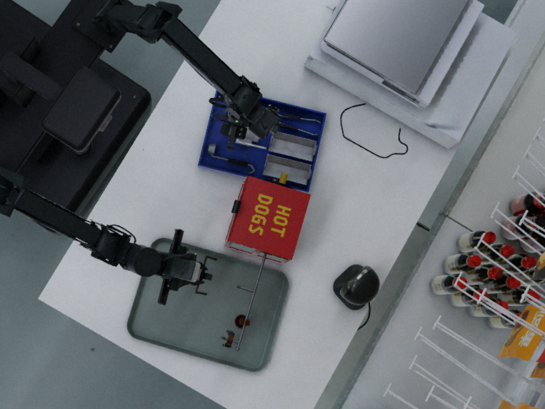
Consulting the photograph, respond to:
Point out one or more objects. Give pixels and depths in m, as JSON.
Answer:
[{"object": "warmer", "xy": [276, 235], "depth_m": 2.154}, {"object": "long grey tray", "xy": [286, 141], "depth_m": 2.358}, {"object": "bottle", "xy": [458, 262], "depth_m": 2.479}]

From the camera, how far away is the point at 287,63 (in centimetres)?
240.1

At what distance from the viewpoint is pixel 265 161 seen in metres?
2.360

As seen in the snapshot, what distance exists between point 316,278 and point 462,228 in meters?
0.538

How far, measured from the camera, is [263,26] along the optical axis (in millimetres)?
2405

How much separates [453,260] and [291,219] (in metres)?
0.584

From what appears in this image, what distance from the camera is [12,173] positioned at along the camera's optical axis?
6.223 feet

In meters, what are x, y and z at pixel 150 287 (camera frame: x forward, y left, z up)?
(2.303, 0.297, -0.201)

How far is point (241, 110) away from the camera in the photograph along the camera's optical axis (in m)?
2.045

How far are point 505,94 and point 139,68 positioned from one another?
1.189 metres

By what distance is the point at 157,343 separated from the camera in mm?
2279

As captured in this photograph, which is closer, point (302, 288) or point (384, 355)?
point (302, 288)

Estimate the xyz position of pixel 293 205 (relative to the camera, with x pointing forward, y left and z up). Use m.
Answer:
(2.165, -0.049, -0.002)

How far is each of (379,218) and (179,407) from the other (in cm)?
104.1

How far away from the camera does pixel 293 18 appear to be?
2.415m

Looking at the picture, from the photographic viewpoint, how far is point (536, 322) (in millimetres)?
2060

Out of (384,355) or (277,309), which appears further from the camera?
(384,355)

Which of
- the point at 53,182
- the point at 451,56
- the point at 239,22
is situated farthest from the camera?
the point at 53,182
